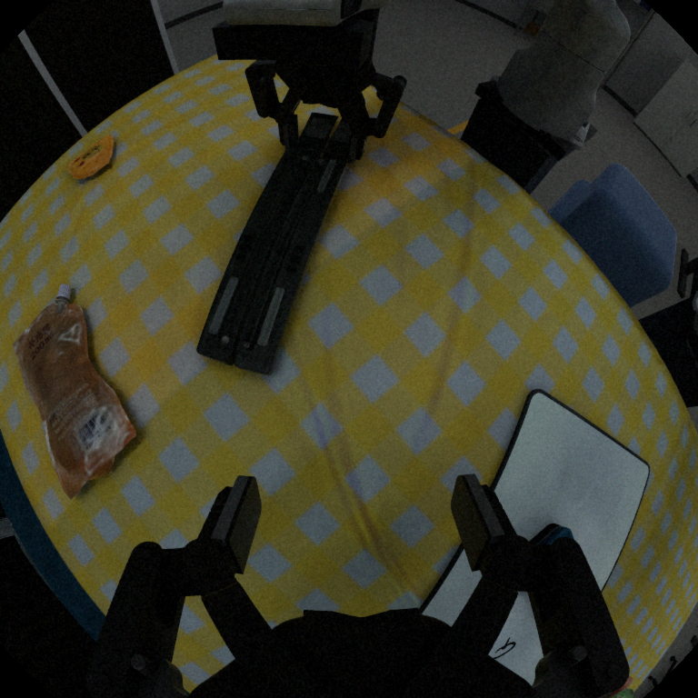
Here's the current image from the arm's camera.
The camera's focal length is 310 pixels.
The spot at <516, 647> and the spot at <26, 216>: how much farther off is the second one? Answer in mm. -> 71
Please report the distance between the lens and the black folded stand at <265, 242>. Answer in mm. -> 243
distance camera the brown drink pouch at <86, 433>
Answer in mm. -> 181
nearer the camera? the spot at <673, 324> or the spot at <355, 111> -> spot at <355, 111>
